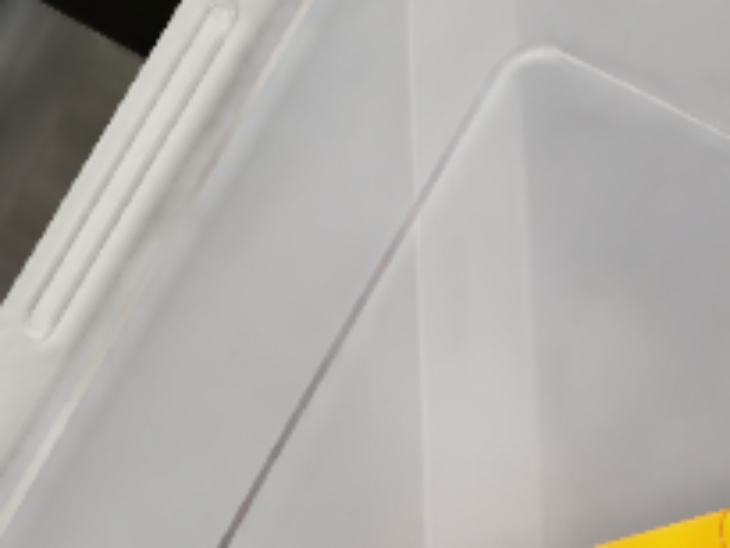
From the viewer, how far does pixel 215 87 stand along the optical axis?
0.535m

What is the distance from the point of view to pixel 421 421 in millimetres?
487

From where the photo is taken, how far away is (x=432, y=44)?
0.512 m

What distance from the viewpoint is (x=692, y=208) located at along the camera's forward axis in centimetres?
46.6

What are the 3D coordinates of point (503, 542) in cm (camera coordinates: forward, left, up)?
(46.7, -2.7, -5.2)

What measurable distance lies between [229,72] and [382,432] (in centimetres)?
9.4

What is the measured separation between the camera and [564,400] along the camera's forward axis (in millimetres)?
470

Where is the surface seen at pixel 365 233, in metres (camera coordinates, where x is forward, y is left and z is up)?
(0.508, 0.000, 0.009)

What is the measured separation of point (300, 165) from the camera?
52.3 cm

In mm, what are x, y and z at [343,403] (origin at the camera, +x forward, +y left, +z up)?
(499, 4, -27)

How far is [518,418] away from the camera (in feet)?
1.556

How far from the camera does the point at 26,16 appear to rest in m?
1.566

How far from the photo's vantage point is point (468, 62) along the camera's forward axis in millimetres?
505
